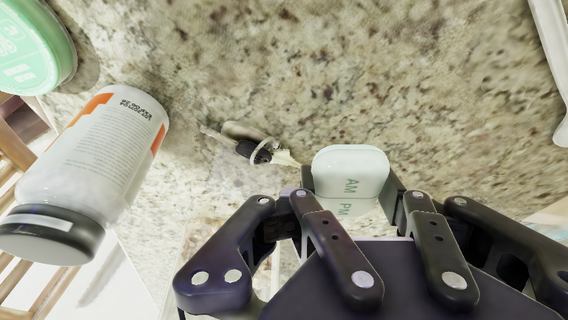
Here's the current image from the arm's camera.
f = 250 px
Prompt: Which lies at a shorter distance from the camera: the white pill bottle @ (115, 159) or the keys @ (245, 143)?
Response: The white pill bottle.

Prompt: Guess how far the surface at (477, 92) is from the lens.
Response: 0.175 metres.

Prompt: the depth at the surface at (53, 155)?
Response: 0.126 metres.

